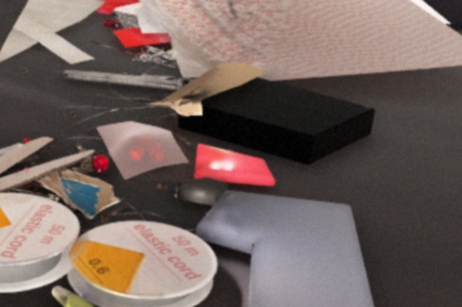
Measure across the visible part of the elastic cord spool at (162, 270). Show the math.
Actual size ≈ 6.0 cm
Edge pixels: (70, 260), (212, 276)
Size in pixels = √((212 - 70)² + (276 - 260)²) = 143 px
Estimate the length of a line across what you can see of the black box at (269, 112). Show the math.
Actual size ≈ 11.2 cm
Edge pixels: (181, 86), (361, 139)
Size in pixels = √((361 - 181)² + (139 - 86)²) = 188 px
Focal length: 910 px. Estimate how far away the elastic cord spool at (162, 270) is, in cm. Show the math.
Distance = focal length × actual size / size in pixels = 910 × 6.0 / 143 = 38.2 cm
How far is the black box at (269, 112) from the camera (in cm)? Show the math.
Distance = focal length × actual size / size in pixels = 910 × 11.2 / 188 = 54.2 cm
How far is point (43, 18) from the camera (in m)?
0.699
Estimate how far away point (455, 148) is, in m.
0.544
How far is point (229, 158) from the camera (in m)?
0.492
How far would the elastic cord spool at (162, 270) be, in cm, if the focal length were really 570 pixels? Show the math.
Distance = focal length × actual size / size in pixels = 570 × 6.0 / 143 = 23.9 cm
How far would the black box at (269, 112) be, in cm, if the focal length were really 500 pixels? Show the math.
Distance = focal length × actual size / size in pixels = 500 × 11.2 / 188 = 29.8 cm
